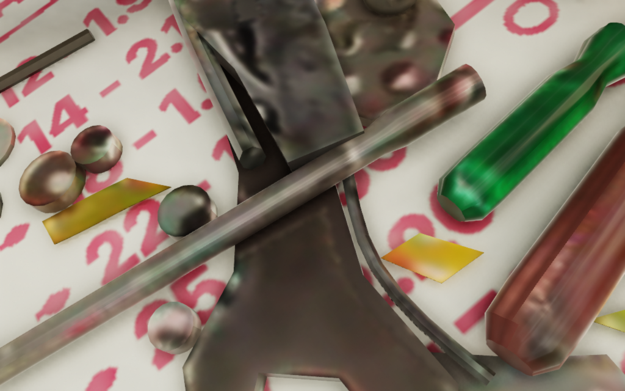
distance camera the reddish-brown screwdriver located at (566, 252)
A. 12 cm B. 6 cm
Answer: A
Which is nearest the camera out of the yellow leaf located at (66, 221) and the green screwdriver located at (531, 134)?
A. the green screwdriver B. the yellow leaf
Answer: A
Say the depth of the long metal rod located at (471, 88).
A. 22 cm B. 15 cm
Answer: B
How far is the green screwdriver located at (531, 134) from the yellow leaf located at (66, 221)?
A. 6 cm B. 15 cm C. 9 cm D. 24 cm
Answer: B
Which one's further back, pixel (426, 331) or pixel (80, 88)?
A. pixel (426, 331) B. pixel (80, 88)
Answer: B
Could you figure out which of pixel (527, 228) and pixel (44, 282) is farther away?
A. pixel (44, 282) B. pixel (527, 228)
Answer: A
